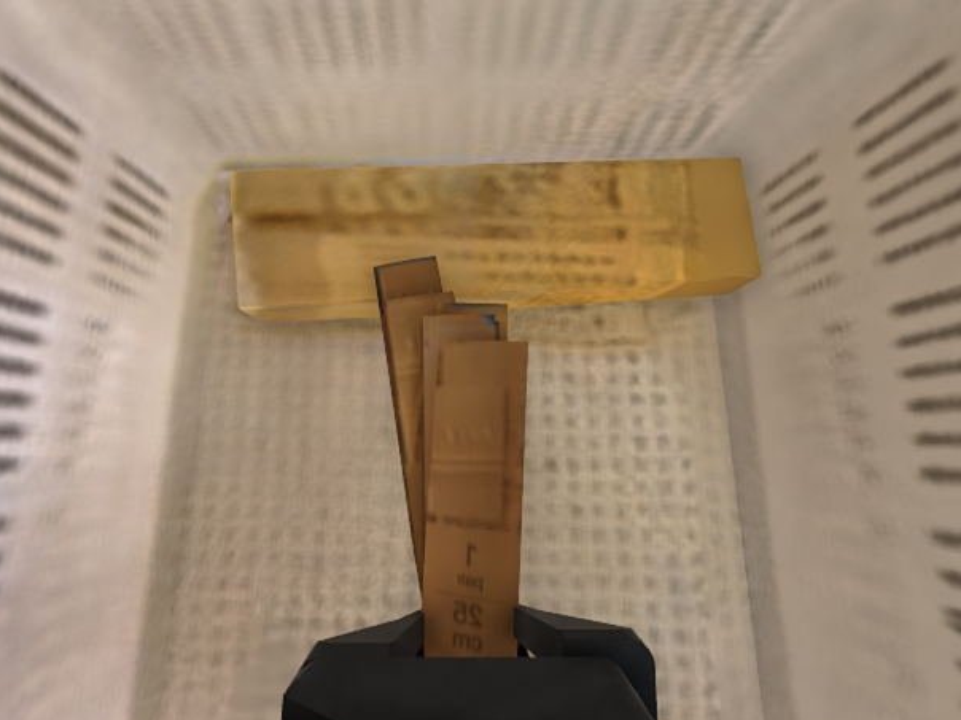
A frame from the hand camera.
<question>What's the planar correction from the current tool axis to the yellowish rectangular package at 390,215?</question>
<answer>Left 3.8cm; up 18.9cm.</answer>
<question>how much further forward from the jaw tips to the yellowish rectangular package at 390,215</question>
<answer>2.5cm.</answer>
